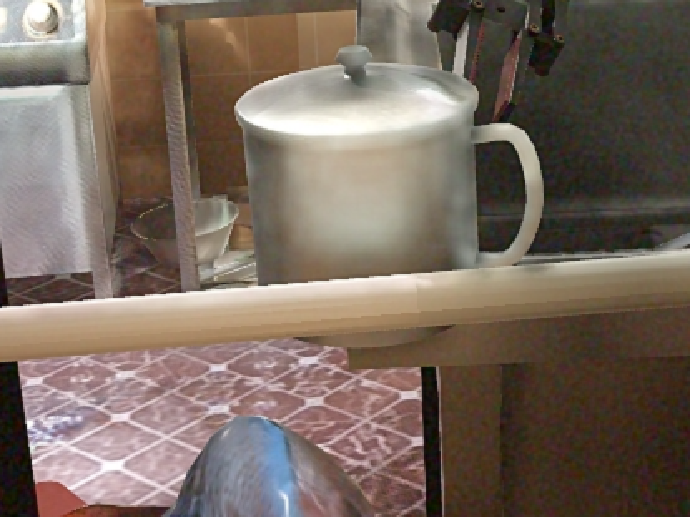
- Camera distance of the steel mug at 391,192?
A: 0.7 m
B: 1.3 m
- A: 0.7 m
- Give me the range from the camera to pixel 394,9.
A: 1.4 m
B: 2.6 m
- A: 1.4 m
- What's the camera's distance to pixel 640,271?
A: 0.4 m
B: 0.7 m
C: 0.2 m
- B: 0.7 m
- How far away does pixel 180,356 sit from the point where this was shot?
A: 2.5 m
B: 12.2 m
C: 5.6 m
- A: 2.5 m
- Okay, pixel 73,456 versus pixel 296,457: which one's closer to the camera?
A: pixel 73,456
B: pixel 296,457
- B: pixel 296,457
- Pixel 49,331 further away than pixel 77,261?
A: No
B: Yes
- A: No
